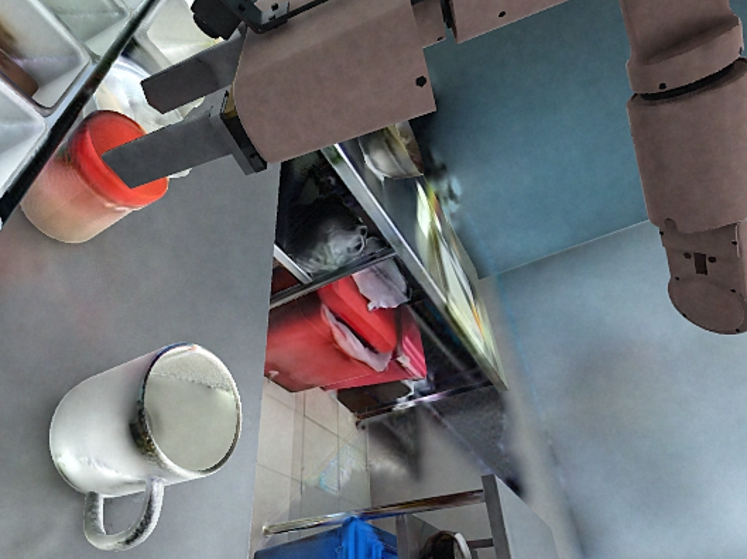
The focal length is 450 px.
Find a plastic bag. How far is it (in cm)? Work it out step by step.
Position in the image: (341, 235)
Edge pixels: (283, 247), (362, 221)
Size in the image = √((362 - 283)² + (247 - 221)²) = 83 px
Real size ≈ 26.2 cm
Distance from the camera = focal length · real size / size in the image = 450 · 26.2 / 83 = 142.0 cm
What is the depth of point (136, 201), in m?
0.319
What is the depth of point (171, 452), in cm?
34.4
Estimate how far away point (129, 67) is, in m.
0.416
